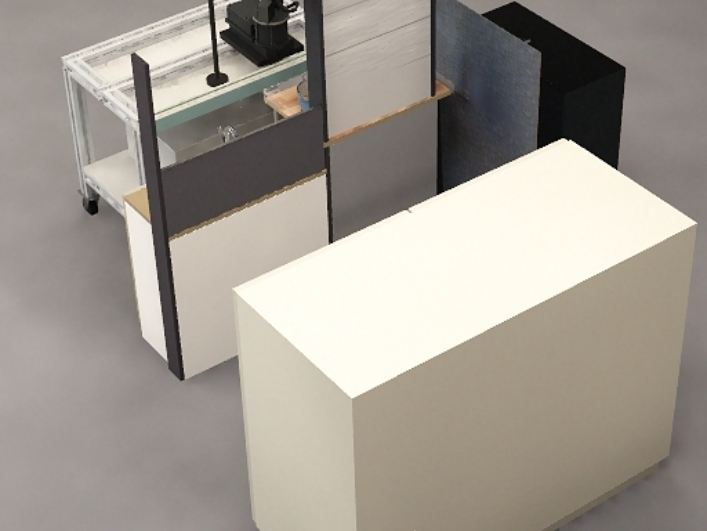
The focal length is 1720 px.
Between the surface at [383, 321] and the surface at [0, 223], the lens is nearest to the surface at [383, 321].
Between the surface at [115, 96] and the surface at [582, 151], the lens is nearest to the surface at [582, 151].
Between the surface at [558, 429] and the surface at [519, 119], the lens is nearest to the surface at [558, 429].
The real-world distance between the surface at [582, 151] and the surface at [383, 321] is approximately 0.71 m.
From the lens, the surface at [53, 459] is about 4.00 m away.
